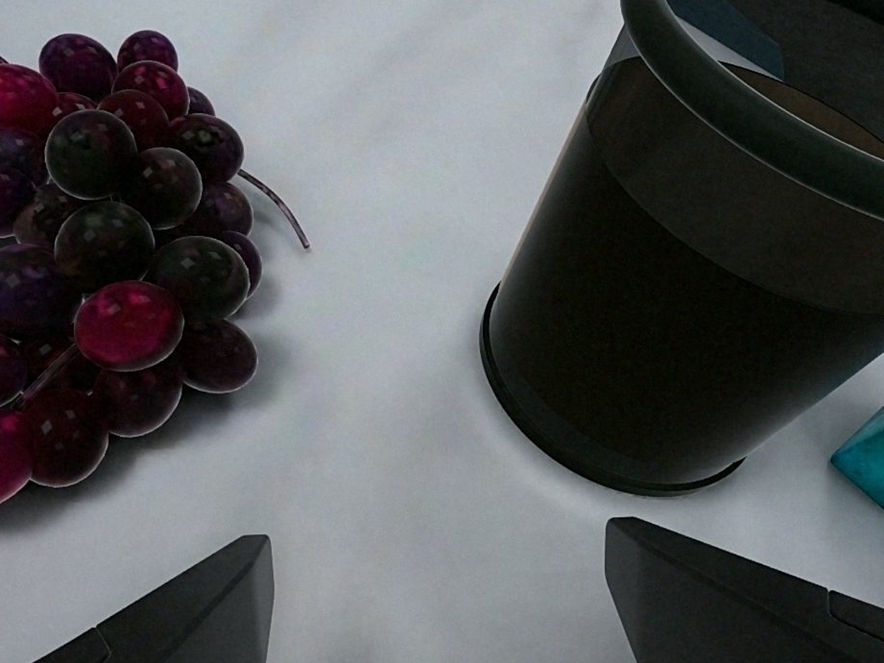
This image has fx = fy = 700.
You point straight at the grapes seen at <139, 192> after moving 63 millimeters to the left and 57 millimeters up.
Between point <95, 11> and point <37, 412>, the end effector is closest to point <37, 412>.
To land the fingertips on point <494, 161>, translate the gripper 35 millimeters to the right, 70 millimeters up and 165 millimeters forward.
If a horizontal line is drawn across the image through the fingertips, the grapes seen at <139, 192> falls above it.
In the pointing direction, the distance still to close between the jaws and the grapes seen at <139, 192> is 65 millimeters.
